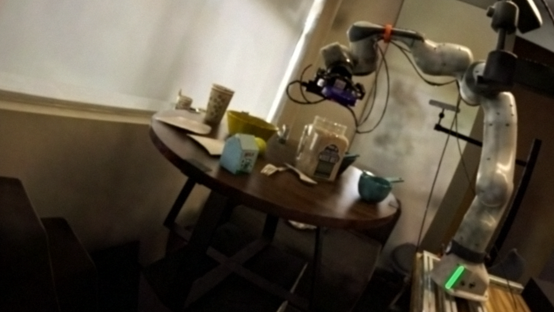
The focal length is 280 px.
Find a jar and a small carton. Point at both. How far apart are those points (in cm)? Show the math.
Jar: at (330, 147), depth ≈ 69.2 cm
Small carton: at (237, 146), depth ≈ 52.4 cm
Offset across the image ≈ 18.9 cm
Depth offset = 69.2 - 52.4 = 16.8 cm
Distance = sqrt(offset across the image^2 + depth offset^2) = sqrt(18.9^2 + 16.8^2) = 25.3 cm
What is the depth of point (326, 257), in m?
1.516
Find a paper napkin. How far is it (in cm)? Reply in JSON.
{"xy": [185, 123], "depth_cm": 72.4}
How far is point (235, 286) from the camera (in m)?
0.764
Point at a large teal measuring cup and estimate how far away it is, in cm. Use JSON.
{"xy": [364, 186], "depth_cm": 66.8}
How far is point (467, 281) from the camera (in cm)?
64.5
